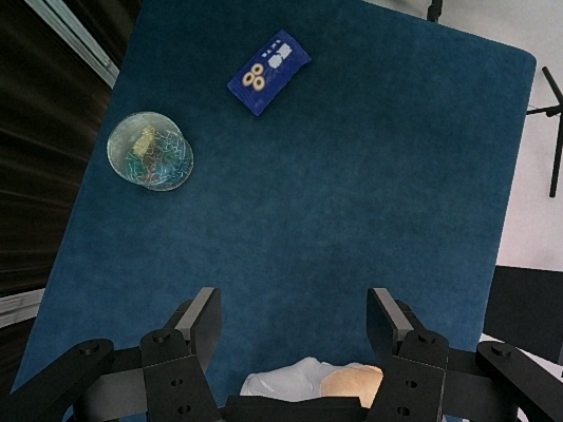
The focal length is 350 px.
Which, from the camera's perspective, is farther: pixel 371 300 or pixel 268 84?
pixel 268 84

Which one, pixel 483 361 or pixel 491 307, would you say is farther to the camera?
pixel 491 307

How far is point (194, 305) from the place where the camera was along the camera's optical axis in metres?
0.128

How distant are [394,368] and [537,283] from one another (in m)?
0.656

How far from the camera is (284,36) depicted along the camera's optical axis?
51.4 cm

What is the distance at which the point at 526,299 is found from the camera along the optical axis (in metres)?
0.594

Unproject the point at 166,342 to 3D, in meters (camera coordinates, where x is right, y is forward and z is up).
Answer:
(-0.034, 0.102, -0.038)

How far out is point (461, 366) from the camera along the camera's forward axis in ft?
0.316

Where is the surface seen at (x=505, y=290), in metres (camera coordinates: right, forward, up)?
(0.428, 0.650, -0.152)

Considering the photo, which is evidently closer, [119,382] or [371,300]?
[119,382]

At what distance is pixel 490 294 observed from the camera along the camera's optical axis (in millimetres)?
687

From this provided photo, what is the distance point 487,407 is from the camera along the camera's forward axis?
93 millimetres

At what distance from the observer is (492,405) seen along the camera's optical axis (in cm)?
9.2

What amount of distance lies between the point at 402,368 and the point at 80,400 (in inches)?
3.37

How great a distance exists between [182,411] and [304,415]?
2.6 centimetres

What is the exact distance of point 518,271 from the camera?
0.634 meters
